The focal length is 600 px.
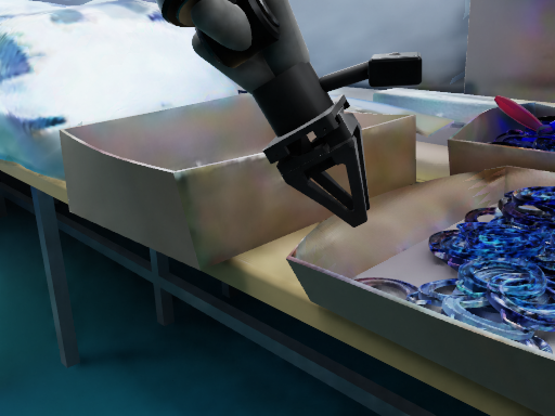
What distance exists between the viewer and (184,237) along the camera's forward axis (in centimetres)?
60.5

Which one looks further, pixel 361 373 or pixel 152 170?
pixel 361 373

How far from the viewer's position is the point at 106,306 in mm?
2107

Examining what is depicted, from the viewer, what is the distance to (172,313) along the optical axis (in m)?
1.976

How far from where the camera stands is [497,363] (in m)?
0.384

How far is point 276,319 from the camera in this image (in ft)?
6.503

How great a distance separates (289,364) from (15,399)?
75.2 centimetres

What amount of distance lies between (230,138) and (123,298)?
136.0 cm

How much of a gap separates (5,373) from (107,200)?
4.236 ft

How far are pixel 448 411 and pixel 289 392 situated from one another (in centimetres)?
40.7

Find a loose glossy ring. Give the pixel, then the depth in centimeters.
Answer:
(395, 284), 54.2 centimeters

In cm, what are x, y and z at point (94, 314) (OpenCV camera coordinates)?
(-62.1, 36.3, 205.1)

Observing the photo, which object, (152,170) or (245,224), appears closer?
(152,170)

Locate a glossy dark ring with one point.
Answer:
(534, 223)

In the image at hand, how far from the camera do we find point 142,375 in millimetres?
1708

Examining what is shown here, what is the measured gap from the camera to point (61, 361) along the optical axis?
1781mm

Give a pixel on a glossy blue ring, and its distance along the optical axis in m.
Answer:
[539,244], 0.575 m

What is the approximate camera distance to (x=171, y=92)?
0.988 metres

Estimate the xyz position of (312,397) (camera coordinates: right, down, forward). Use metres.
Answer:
(0.093, 0.499, 1.590)

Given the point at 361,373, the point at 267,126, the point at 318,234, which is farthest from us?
the point at 361,373
